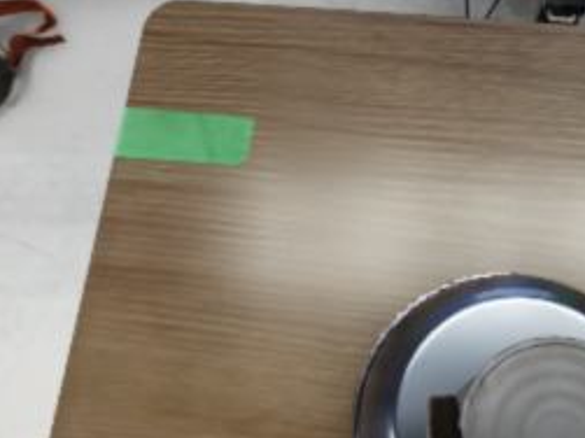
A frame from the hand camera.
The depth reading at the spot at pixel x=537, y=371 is 13.8cm.
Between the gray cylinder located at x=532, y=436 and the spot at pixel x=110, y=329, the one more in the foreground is the gray cylinder located at x=532, y=436.
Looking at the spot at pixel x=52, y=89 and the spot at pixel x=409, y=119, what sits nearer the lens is the spot at pixel x=409, y=119.
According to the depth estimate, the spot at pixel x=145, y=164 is 31.1cm from the camera.
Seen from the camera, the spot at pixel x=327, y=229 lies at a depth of 28.5cm.
